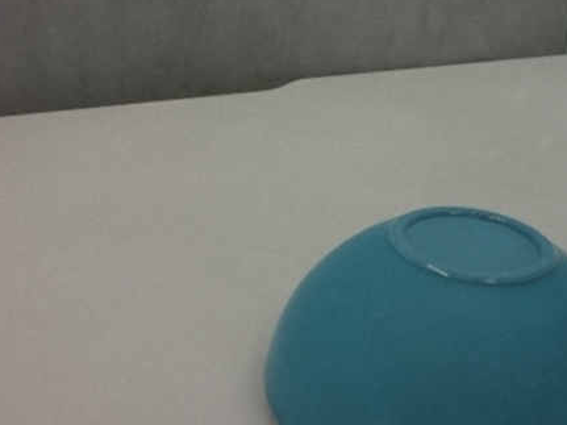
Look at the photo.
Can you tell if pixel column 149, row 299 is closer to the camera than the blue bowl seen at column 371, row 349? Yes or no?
no
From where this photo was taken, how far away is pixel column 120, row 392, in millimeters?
about 303 mm
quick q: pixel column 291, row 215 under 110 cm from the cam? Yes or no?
yes
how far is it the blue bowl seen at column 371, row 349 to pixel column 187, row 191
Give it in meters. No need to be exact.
about 0.25 m
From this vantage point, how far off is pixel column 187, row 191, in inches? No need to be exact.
about 19 in
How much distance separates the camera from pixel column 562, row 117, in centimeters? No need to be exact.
about 67 cm
